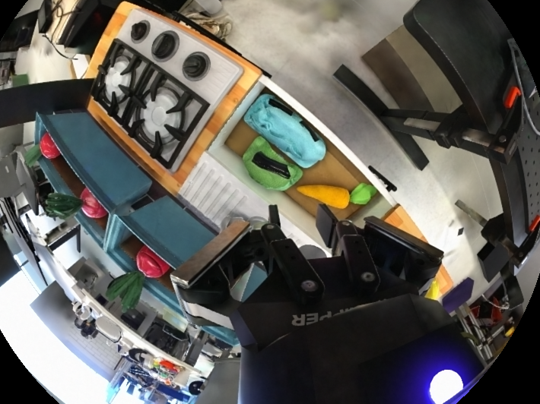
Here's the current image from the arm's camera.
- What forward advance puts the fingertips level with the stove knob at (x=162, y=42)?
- About 0.148 m, forward only.
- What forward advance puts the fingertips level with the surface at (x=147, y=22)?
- About 0.168 m, forward only.
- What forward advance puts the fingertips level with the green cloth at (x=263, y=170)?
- About 0.201 m, forward only.
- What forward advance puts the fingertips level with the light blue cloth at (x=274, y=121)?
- About 0.219 m, forward only.
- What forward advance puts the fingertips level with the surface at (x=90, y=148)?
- About 0.105 m, forward only.
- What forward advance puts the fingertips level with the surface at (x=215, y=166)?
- About 0.181 m, forward only.
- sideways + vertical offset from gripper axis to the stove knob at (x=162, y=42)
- Go 0.189 m left and 0.224 m up.
